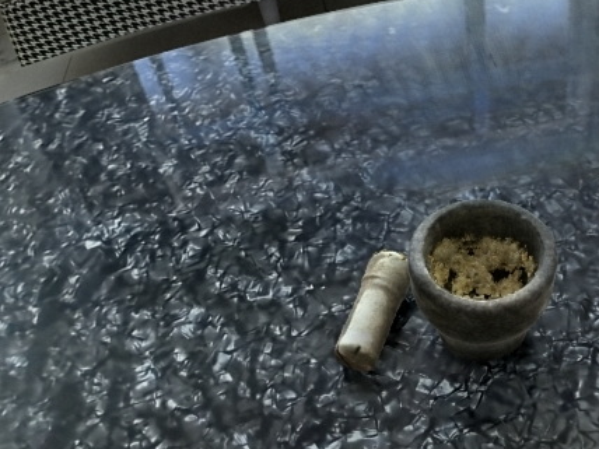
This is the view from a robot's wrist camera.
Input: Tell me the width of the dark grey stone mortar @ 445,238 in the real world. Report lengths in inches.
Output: roughly 4.3 inches
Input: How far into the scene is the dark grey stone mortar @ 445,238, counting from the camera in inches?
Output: Close to 19.7 inches.
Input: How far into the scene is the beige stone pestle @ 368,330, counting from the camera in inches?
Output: Depth: 20.2 inches.
